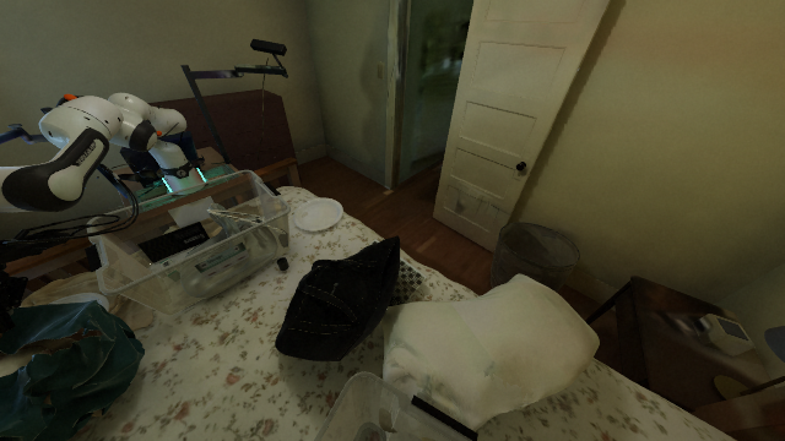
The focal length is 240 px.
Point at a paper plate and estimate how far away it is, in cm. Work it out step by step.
Pixel: (314, 219)
Edges: (293, 214), (342, 214)
Apparent size = 342 - 293 = 49 px
True size: about 25.2 cm
Distance from the camera = focal length * true size / apparent size = 240 * 25.2 / 49 = 123.4 cm
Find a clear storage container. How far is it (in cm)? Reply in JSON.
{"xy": [122, 277], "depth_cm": 71.9}
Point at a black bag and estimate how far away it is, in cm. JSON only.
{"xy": [326, 312], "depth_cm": 74.1}
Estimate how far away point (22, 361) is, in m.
0.51
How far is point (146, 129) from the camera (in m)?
0.80
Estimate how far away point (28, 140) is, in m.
0.91
